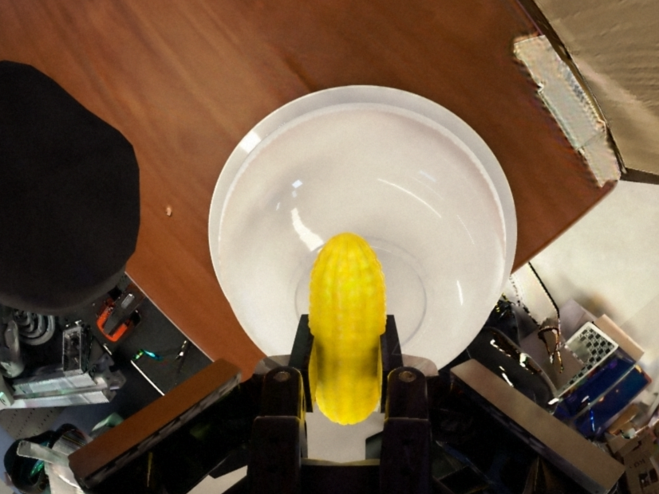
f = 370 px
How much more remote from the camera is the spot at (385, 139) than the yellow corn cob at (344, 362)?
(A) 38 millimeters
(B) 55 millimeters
A
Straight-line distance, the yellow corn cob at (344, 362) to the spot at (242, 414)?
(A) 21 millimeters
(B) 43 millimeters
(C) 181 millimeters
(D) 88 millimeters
B
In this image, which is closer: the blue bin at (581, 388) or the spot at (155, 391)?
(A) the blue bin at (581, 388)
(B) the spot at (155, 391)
B
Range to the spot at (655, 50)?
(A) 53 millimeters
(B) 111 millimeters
B
